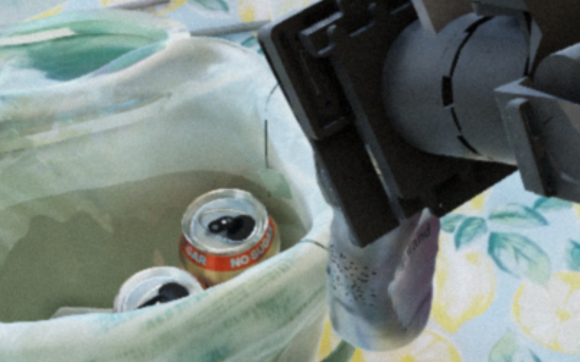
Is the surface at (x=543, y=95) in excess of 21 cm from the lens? yes
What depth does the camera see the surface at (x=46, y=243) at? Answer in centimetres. 101.4 cm
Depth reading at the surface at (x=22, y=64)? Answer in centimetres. 102.1 cm
